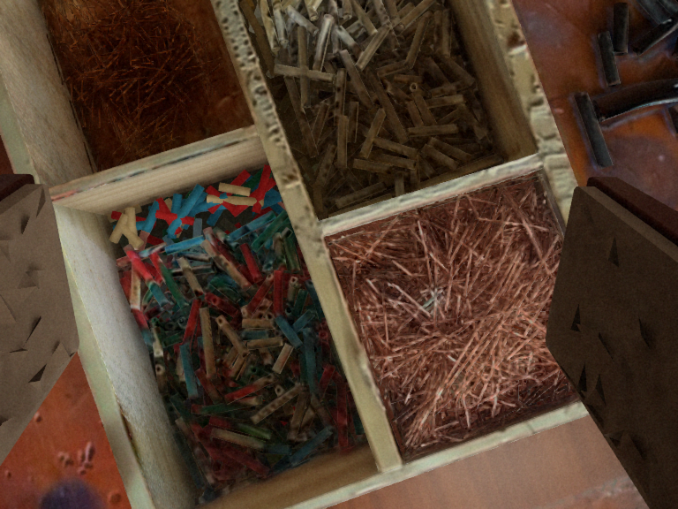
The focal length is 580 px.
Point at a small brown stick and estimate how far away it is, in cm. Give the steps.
Pixel: (380, 89)
Opposite edges: (372, 75), (404, 143)
Size in the image = √((404 − 372)² + (143 − 75)²) = 75 px
Physical size ≈ 2.3 cm
Depth = focal length × physical size / size in the image = 580 × 2.3 / 75 = 17.8 cm
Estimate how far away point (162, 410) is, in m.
0.18
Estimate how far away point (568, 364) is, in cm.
7.0
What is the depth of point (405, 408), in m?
0.16
